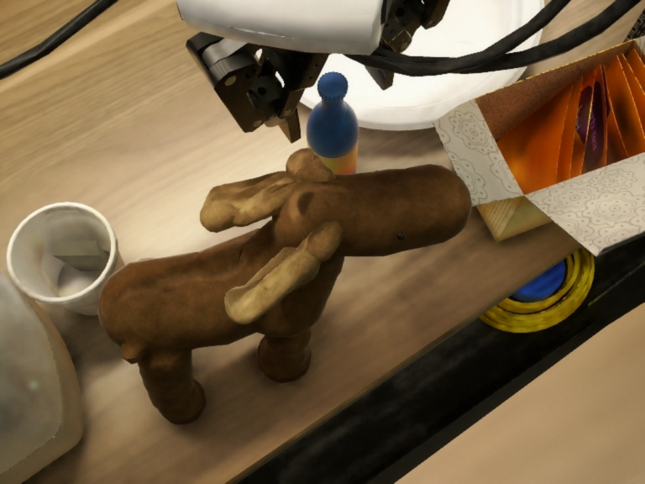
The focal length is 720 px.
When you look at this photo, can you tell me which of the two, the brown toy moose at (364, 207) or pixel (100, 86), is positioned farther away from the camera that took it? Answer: Of the brown toy moose at (364, 207) and pixel (100, 86), the more distant from the viewpoint is pixel (100, 86).
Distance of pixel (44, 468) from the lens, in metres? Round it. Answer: The distance between the camera and pixel (44, 468) comes out to 0.43 m.
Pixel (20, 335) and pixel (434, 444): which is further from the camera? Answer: Depth comparison of pixel (20, 335) and pixel (434, 444): the farther is pixel (434, 444).
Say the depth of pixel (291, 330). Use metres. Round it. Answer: From the viewpoint of this photo, pixel (291, 330) is 0.36 m away.
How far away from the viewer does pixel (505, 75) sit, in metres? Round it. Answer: The distance between the lens and pixel (505, 75) is 0.50 m.
